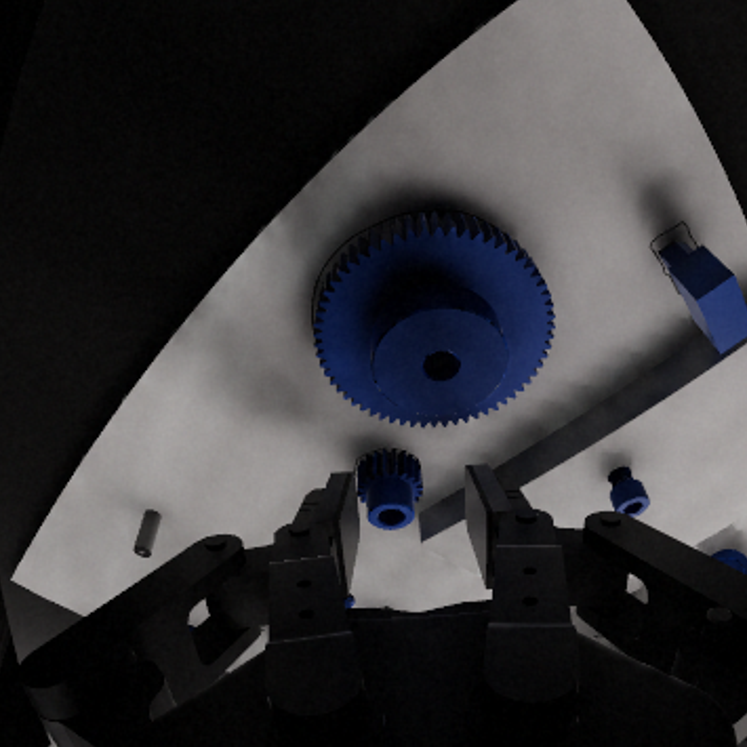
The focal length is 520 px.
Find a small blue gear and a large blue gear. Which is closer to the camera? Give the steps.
Small blue gear: pixel (386, 501), depth: about 16.0 cm
Large blue gear: pixel (432, 306), depth: about 11.3 cm
Comparison: 11.3 < 16.0
Closer to the camera: large blue gear
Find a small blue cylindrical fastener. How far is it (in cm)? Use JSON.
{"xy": [626, 497], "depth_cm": 15.6}
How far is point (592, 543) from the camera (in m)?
0.104
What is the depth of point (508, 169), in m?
0.112
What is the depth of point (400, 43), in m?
0.096
